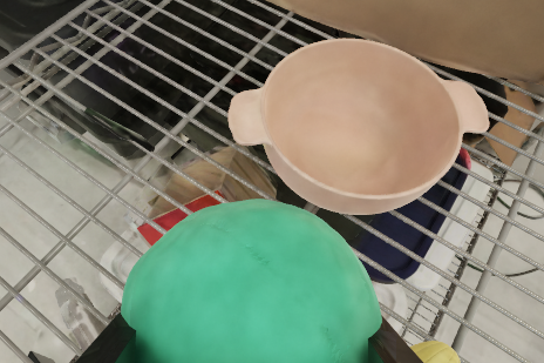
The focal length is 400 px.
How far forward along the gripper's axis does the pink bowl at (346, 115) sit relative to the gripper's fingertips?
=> 19.7 cm
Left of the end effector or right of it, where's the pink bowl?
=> right
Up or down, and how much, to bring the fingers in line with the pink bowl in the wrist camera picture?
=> 8.7 cm up
